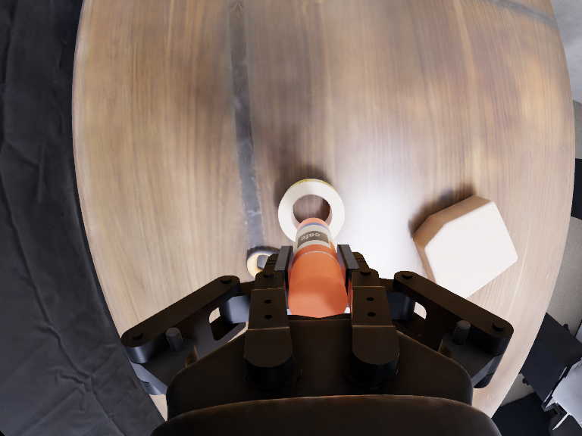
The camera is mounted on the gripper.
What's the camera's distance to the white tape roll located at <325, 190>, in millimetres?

242 millimetres

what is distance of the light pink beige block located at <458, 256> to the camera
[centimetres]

23.5 centimetres

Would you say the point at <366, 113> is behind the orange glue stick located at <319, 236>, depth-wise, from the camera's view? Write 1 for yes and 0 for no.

1

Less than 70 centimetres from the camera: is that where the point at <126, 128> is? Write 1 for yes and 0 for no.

1

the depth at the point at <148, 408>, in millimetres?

467 millimetres

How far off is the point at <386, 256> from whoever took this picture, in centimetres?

28.2 centimetres

